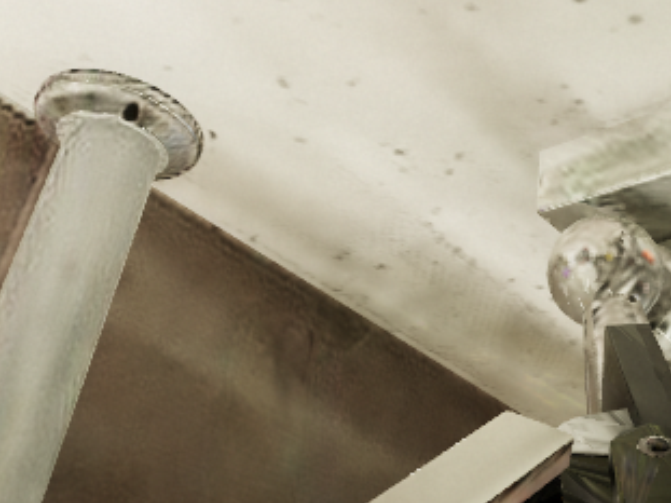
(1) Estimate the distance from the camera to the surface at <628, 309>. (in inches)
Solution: Depth: 7.8 in.
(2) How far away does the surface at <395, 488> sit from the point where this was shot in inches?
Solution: Somewhere near 4.4 in.
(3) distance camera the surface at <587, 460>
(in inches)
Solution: I'd estimate 5.1 in.
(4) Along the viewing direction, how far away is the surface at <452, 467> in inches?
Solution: Looks like 4.5 in.
